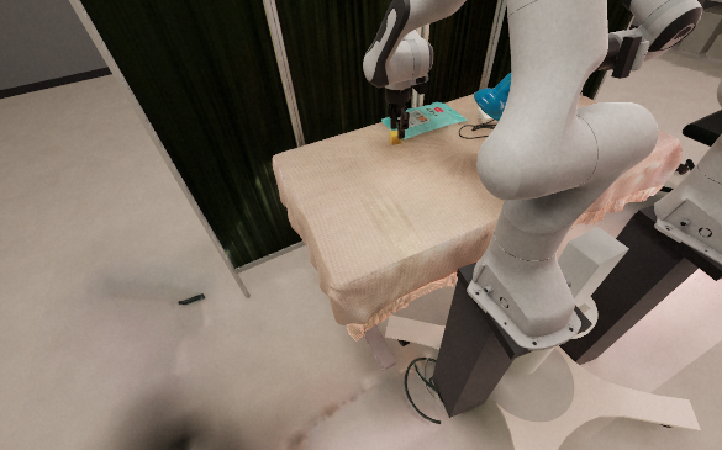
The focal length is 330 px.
Going straight from pixel [664, 17] to the teal plastic packet at [428, 122] covers 633 millimetres.
Seen from the camera, the teal plastic packet at [428, 122] lies at a depth of 1183 millimetres.
Pixel [433, 132] and pixel [505, 38] are 618 millimetres apart.
Of pixel [664, 17] and pixel [505, 38], the shallower in depth is pixel [664, 17].
Measured from the camera, pixel [433, 132] is 1174 millimetres away.
In this image, the depth of pixel [240, 131] is roughly 1073 millimetres.
Comparing pixel [507, 61] and pixel [495, 354], the more distant object is pixel [507, 61].
Looking through the camera, pixel [375, 190] is about 980 millimetres away.
